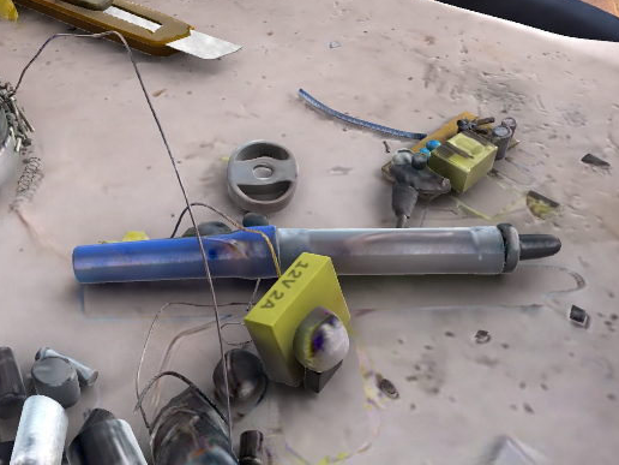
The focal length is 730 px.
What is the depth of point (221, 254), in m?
0.260
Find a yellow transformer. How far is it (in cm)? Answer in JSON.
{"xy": [314, 311], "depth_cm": 23.7}
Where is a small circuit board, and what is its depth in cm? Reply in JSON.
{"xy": [431, 159], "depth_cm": 30.7}
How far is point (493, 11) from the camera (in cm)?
48.9
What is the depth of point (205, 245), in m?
0.261
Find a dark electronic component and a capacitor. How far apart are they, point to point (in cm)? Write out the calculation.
Dark electronic component: at (199, 441), depth ≈ 21.4 cm
Capacitor: at (52, 376), depth ≈ 22.6 cm
Difference across the image ≈ 5.0 cm
Depth difference = 22.6 - 21.4 = 1.2 cm
Total distance = √(difference across the image² + depth difference²) = √(5.0² + 1.2²) = 5.1 cm
